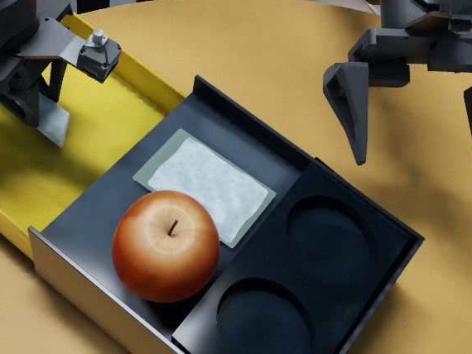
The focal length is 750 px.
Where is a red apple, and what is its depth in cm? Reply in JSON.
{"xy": [175, 247], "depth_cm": 52.7}
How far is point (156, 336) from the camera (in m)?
0.535
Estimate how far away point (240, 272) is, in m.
0.576
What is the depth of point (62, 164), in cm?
68.4
